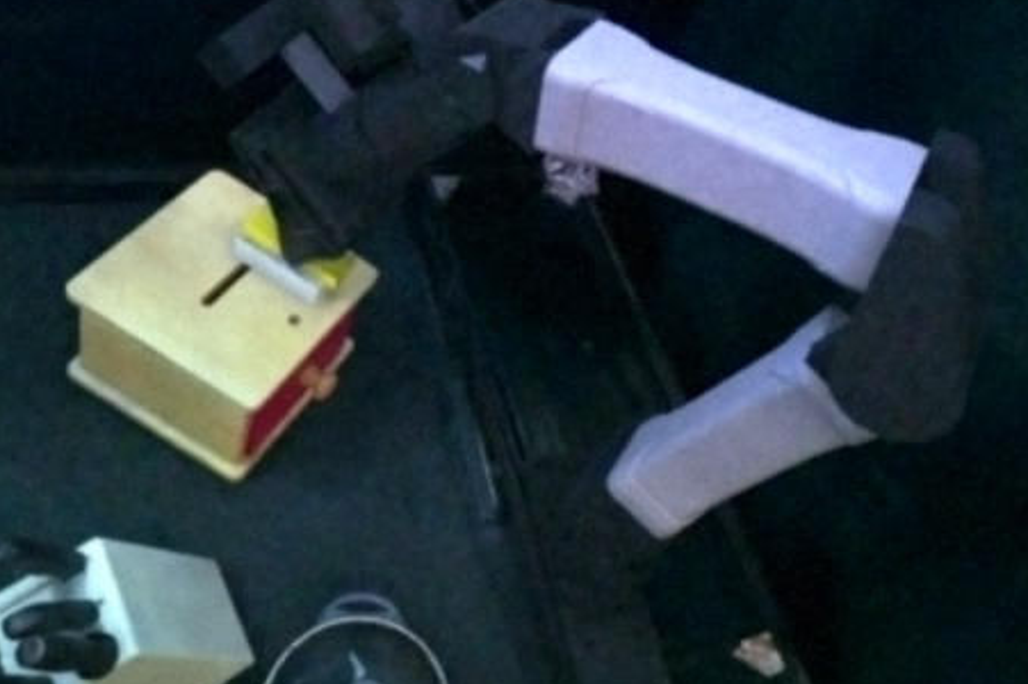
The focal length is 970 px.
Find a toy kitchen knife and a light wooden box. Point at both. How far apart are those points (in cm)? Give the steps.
Toy kitchen knife: at (58, 623), depth ~ 47.0 cm
Light wooden box: at (140, 340), depth ~ 63.2 cm
Offset across the image ~ 12.2 cm
Depth offset = 63.2 - 47.0 = 16.2 cm
Total distance = sqrt(offset across the image**2 + depth offset**2) = sqrt(12.2**2 + 16.2**2) = 20.3 cm
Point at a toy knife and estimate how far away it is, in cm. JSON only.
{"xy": [62, 566], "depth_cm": 49.6}
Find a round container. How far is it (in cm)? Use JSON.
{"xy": [340, 614], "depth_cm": 62.7}
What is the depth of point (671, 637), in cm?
75.4
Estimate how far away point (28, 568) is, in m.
0.482
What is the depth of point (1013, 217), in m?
0.733
